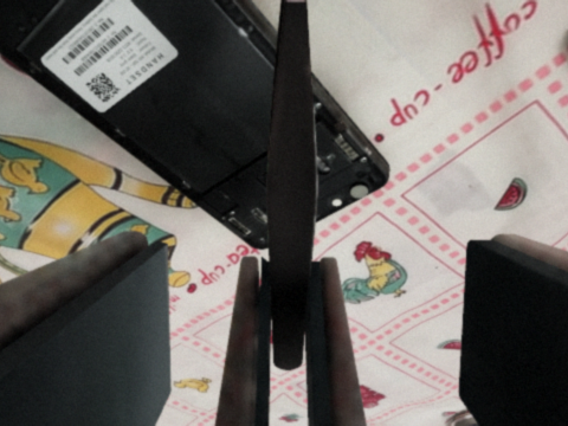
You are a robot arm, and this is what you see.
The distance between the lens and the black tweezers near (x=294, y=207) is 89 mm.
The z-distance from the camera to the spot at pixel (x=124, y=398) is 46 mm.
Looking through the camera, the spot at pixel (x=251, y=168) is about 191 mm away.
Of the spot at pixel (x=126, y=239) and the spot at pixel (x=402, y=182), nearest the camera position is the spot at pixel (x=126, y=239).
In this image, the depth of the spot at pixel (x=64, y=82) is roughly 165 mm.
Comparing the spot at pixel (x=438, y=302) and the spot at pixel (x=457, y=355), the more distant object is the spot at pixel (x=457, y=355).
